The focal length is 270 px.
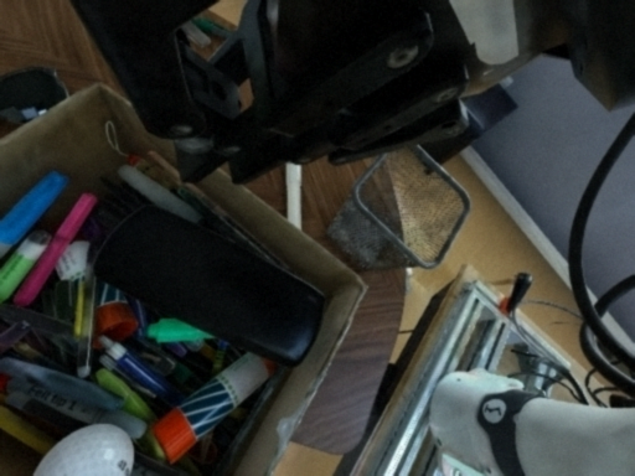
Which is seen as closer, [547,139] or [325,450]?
[325,450]

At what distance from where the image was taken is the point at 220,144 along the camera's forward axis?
0.275ft

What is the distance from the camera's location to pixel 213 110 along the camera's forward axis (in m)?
0.07

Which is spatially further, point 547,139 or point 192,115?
point 547,139

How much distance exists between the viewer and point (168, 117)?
0.06 meters

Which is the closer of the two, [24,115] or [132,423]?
[132,423]

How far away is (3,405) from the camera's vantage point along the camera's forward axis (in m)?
0.16

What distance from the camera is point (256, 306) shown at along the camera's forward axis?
0.616ft

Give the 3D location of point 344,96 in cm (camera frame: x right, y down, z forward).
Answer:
(0.6, -3.3, 6.3)

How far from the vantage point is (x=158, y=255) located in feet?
0.59

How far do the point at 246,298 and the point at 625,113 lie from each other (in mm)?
1899

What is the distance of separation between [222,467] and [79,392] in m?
0.10

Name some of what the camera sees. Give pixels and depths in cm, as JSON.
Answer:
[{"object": "mesh container", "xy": [366, 257], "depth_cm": 28.5}, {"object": "black glasses case", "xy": [253, 290], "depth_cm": 19.0}, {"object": "glue stick", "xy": [208, 398], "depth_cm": 18.0}, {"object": "green-white marker", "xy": [31, 246], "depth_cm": 17.7}]

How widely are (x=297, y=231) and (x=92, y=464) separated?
162 millimetres

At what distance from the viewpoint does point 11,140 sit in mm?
155

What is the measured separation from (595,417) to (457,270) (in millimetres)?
1395

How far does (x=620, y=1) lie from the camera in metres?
0.03

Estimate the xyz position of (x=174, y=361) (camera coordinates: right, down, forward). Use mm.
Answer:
(-105, 90, 200)
